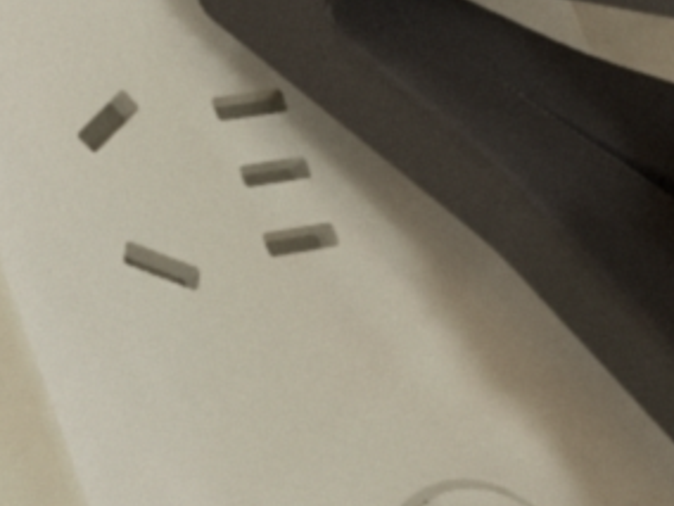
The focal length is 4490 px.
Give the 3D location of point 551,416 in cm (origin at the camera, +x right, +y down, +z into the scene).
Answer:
(1.8, 1.4, 38.3)

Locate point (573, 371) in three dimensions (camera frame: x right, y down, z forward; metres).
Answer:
(0.020, 0.010, 0.386)

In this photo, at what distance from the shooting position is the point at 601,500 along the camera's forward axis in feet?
1.25

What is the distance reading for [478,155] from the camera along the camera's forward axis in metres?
0.36

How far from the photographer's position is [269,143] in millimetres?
379

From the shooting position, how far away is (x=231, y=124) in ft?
1.24

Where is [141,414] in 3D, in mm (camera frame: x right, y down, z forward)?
(-16, 13, 360)

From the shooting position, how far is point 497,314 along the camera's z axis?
38.4 cm

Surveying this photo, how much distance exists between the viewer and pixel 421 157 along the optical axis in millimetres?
362

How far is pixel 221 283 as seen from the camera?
37.0cm

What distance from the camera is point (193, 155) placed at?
374 millimetres

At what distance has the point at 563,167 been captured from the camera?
0.36 meters
